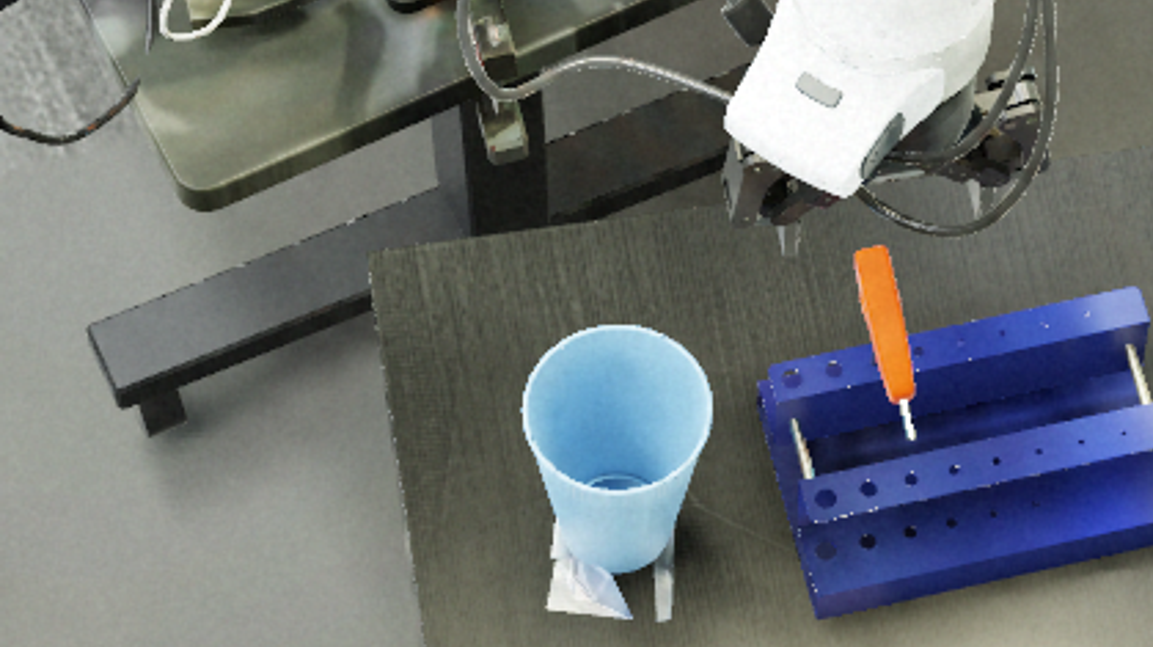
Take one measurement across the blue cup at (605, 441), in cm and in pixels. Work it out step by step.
Actual size: about 8.6 cm
Opposite edges: (523, 410), (690, 474)
Apparent size = sqrt((690 - 523)^2 + (474 - 410)^2) = 179 px
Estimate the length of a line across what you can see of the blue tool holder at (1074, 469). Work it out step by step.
Actual size: about 12.9 cm
Opposite edges: (950, 325), (1006, 577)
Apparent size = sqrt((1006 - 950)^2 + (577 - 325)^2) = 258 px
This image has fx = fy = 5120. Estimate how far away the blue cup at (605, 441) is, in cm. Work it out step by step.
Distance = focal length * actual size / apparent size = 5120 * 8.6 / 179 = 246.0 cm
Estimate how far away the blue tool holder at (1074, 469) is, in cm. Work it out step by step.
Distance = focal length * actual size / apparent size = 5120 * 12.9 / 258 = 256.0 cm
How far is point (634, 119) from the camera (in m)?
3.651
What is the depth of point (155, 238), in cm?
372.4
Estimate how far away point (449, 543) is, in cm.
256.1
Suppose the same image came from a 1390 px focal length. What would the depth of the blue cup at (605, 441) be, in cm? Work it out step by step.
Distance = focal length * actual size / apparent size = 1390 * 8.6 / 179 = 66.8 cm
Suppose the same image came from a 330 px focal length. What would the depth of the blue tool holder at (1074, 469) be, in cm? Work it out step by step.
Distance = focal length * actual size / apparent size = 330 * 12.9 / 258 = 16.5 cm
